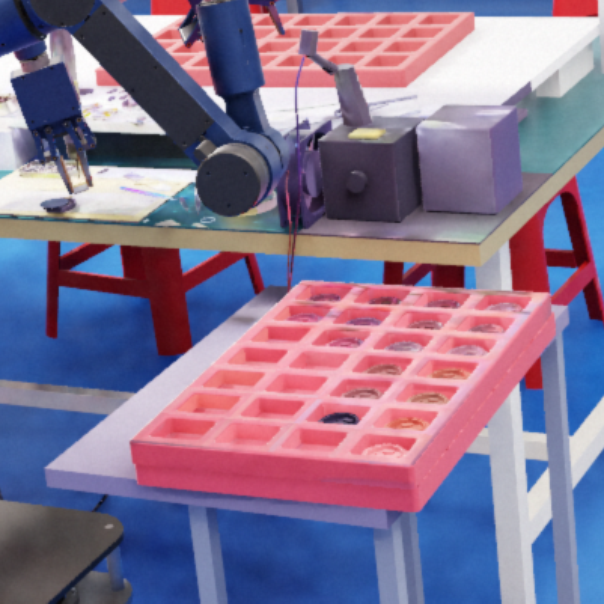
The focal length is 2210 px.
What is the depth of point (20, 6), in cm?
253.5
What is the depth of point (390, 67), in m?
3.380
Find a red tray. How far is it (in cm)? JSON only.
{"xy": [282, 371], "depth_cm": 272.5}
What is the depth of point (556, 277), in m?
4.832
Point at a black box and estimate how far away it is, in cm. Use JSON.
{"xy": [377, 175], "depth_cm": 300.6}
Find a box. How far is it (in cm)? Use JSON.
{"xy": [454, 173], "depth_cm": 300.4}
